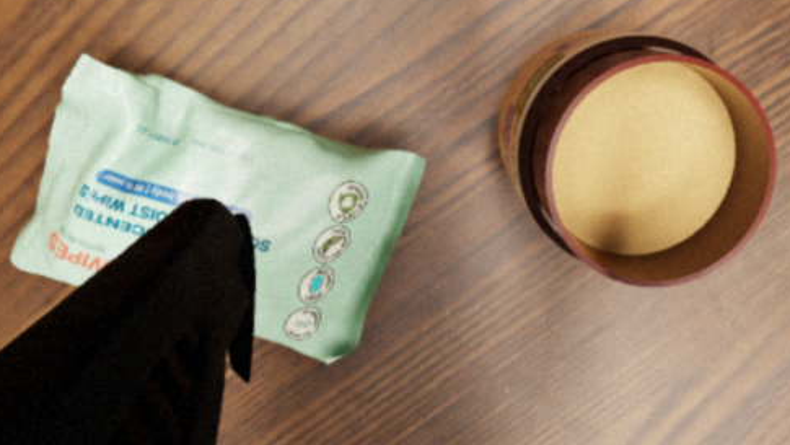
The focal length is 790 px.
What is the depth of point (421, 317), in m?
0.28
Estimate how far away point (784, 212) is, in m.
0.29
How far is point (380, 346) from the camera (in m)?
0.28
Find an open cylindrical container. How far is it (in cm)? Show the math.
Location: (663, 152)
Edge pixels: (516, 74), (753, 232)
Size in the image = √((753 - 516)² + (232 - 74)²) = 285 px
Physical size ≈ 8.5 cm
Distance = focal length · physical size / size in the image = 790 · 8.5 / 285 = 23.6 cm
